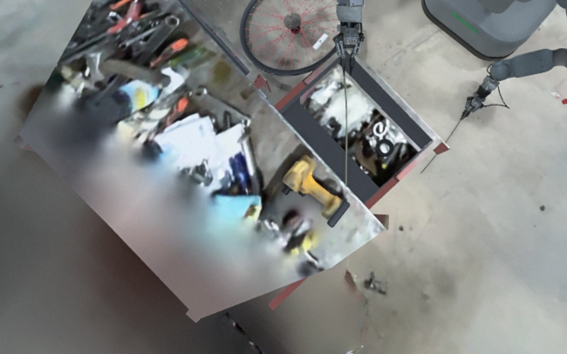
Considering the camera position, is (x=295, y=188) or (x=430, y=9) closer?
(x=295, y=188)

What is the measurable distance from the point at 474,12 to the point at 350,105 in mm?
1012

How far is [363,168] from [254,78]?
463 mm

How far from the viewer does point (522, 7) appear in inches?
66.74

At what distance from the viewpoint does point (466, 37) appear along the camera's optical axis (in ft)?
6.050

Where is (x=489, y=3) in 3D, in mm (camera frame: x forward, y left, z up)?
(1511, -877, 741)

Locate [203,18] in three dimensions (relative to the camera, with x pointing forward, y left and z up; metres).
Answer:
(1.249, 0.256, 0.524)

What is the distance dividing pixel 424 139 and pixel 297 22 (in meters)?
1.067

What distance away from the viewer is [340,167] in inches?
48.19

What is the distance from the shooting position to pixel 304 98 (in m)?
1.253

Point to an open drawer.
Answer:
(377, 123)

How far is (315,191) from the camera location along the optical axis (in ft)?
3.435

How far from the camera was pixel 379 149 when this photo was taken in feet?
3.930

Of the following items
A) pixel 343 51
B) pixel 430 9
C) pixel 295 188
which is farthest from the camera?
pixel 430 9

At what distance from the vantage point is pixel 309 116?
124.7 cm

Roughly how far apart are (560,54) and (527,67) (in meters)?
0.144

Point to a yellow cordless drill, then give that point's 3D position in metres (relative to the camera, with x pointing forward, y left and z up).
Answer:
[333, 207], at (1.031, -0.142, -0.080)

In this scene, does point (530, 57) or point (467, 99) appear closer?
point (530, 57)

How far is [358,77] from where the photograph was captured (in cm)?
124.2
